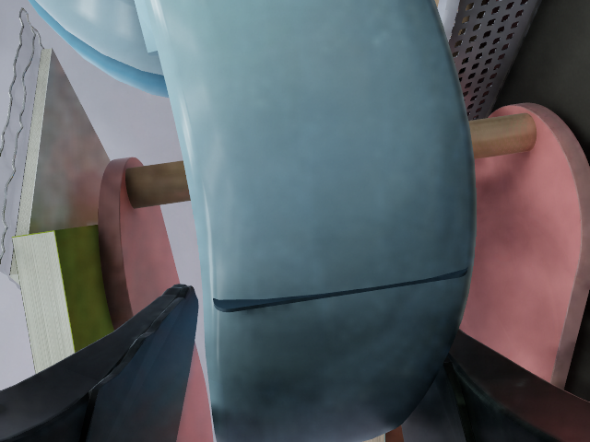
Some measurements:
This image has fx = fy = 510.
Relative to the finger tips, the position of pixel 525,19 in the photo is higher.
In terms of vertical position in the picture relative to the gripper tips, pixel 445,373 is further down.
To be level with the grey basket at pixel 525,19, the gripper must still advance 12.3 inches.
